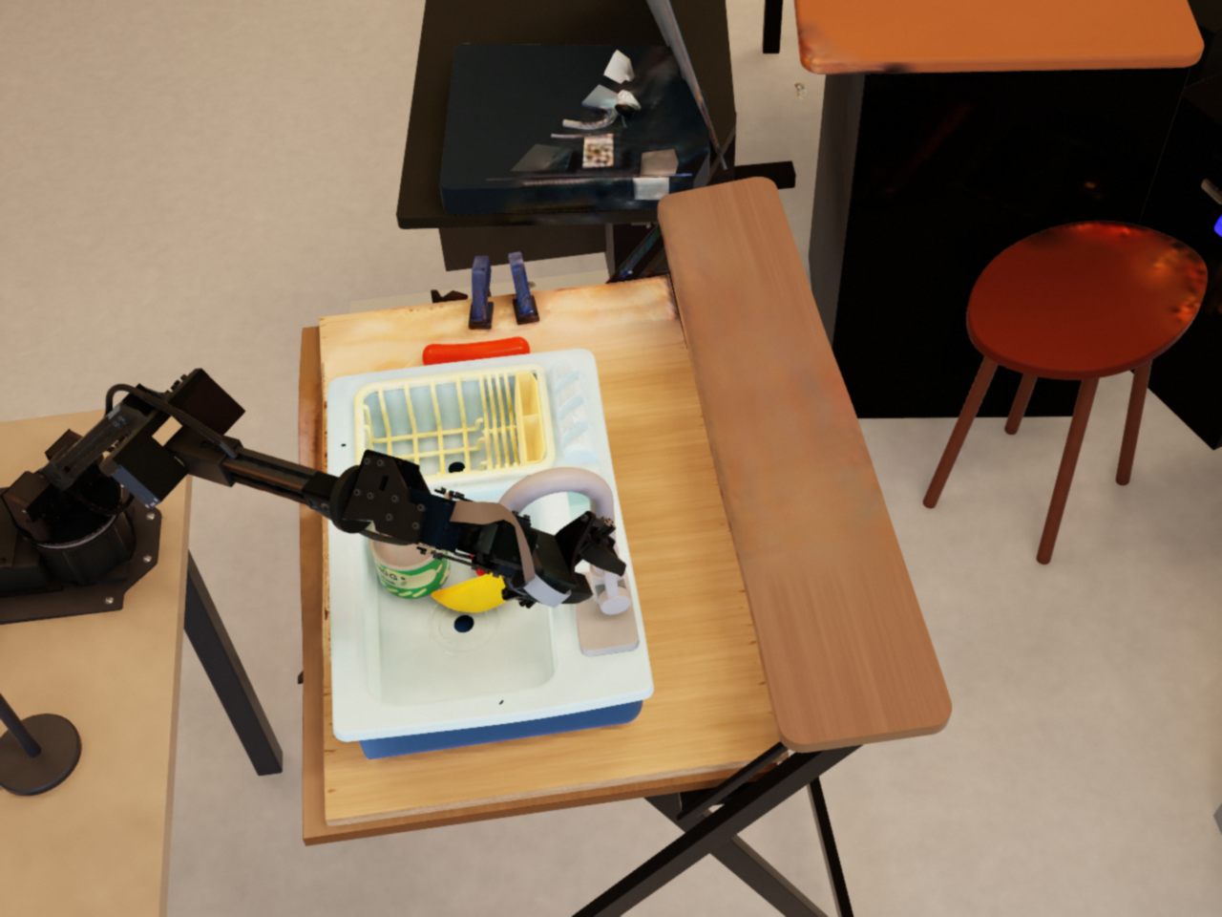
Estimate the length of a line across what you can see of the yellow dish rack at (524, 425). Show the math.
Physical size ≈ 18.2 cm
Edges: (355, 440), (550, 416)
Size in pixels = √((550 - 355)² + (440 - 416)²) = 196 px
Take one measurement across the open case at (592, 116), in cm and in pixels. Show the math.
Physical size ≈ 33.4 cm
Edges: (443, 152), (703, 91)
Size in pixels = √((703 - 443)² + (152 - 91)²) = 267 px
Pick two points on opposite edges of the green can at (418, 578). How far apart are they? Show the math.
Physical size ≈ 6.0 cm
Edges: (379, 578), (447, 578)
Size in pixels = 447 - 379 = 68 px
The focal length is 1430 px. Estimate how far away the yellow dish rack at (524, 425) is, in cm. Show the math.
Depth = focal length · physical size / size in pixels = 1430 · 18.2 / 196 = 132.8 cm
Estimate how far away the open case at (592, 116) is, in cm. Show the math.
Depth = focal length · physical size / size in pixels = 1430 · 33.4 / 267 = 178.9 cm
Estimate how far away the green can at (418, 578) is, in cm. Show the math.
Depth = focal length · physical size / size in pixels = 1430 · 6.0 / 68 = 126.2 cm
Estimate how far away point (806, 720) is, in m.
1.120
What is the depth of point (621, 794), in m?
1.205
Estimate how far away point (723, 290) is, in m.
1.420
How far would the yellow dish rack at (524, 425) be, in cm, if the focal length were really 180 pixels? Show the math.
Depth = focal length · physical size / size in pixels = 180 · 18.2 / 196 = 16.7 cm
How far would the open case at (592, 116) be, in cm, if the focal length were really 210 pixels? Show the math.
Depth = focal length · physical size / size in pixels = 210 · 33.4 / 267 = 26.3 cm
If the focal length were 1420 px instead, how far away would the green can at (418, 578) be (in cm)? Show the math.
Depth = focal length · physical size / size in pixels = 1420 · 6.0 / 68 = 125.3 cm
